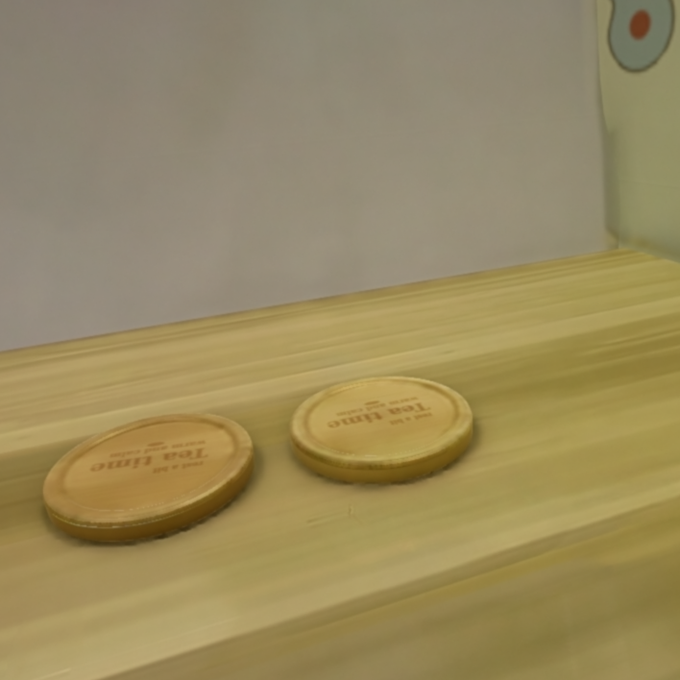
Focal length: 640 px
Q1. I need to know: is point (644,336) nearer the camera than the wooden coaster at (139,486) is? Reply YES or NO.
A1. NO

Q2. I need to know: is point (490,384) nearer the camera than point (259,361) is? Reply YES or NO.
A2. YES

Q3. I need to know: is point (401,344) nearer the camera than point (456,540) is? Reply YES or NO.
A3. NO

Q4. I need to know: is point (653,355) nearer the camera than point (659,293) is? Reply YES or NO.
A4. YES

